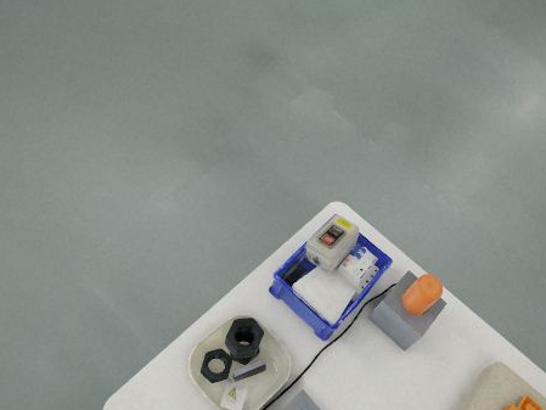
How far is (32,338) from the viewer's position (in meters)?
1.52

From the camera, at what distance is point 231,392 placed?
79.0 centimetres

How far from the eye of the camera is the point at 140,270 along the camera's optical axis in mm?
1698

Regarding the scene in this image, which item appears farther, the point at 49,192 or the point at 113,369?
the point at 49,192

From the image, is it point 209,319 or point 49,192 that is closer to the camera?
point 209,319

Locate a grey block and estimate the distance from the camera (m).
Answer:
(399, 326), 0.855 m

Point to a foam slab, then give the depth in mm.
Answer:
(494, 387), 826 mm

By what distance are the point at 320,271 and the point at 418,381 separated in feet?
0.86

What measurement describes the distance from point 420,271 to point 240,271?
34.49 inches

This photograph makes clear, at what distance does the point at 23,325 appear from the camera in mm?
1543

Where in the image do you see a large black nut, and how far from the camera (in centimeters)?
(238, 350), 78.0 centimeters

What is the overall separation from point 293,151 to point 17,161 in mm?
1038

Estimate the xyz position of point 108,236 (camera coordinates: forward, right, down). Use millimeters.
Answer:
(1748, -560, 109)

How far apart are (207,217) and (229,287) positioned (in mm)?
294

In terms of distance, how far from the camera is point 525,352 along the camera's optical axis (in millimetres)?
1762

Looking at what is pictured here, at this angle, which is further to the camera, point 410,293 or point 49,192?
point 49,192

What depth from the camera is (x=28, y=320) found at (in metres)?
1.55

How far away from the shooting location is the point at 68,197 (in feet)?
5.93

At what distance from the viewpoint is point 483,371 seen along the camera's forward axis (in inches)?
34.35

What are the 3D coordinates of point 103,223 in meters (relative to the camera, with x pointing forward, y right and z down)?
(1.773, -0.585, 0.063)

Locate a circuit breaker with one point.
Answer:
[358,274]
